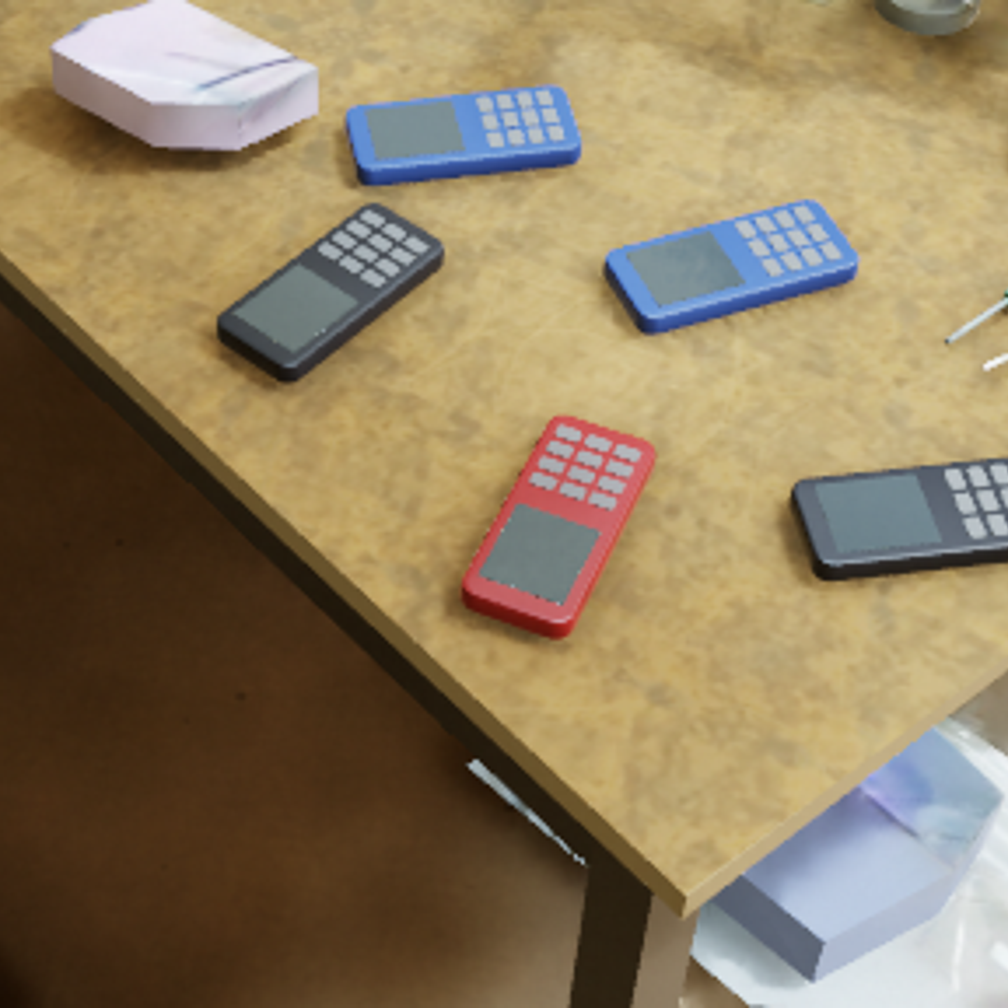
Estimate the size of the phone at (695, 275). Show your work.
True size ≈ 11.2 cm
Edge pixels: (616, 297), (843, 236)
Size in pixels = √((843 - 616)² + (297 - 236)²) = 235 px
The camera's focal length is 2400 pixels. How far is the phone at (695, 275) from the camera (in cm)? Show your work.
Distance = focal length · true size / size in pixels = 2400 · 11.2 / 235 = 114.4 cm
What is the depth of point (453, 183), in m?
1.17
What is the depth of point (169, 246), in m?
1.15
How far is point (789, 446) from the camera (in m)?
1.05
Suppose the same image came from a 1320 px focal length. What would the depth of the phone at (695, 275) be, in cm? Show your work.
Distance = focal length · true size / size in pixels = 1320 · 11.2 / 235 = 62.9 cm
